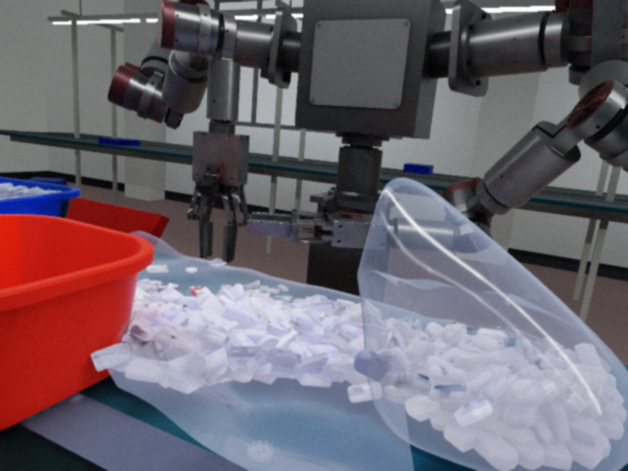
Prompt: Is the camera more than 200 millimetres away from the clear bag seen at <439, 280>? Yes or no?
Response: yes

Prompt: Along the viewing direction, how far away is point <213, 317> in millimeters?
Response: 503 millimetres

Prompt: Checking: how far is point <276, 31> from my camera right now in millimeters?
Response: 986 millimetres

